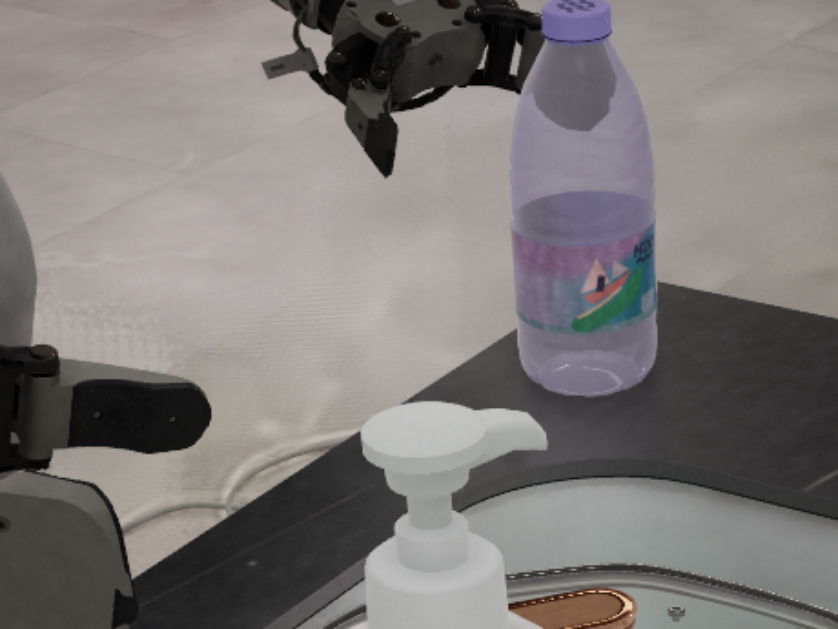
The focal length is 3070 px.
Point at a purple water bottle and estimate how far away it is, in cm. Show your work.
Pixel: (567, 126)
Opposite edges: (578, 40), (587, 397)
Apparent size = √((587 − 578)² + (397 − 40)²) = 357 px
Actual size ≈ 17.9 cm
Distance from the camera = focal length × actual size / apparent size = 3070 × 17.9 / 357 = 153.9 cm
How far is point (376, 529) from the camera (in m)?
1.415
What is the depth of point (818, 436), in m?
1.472
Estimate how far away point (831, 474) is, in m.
1.434
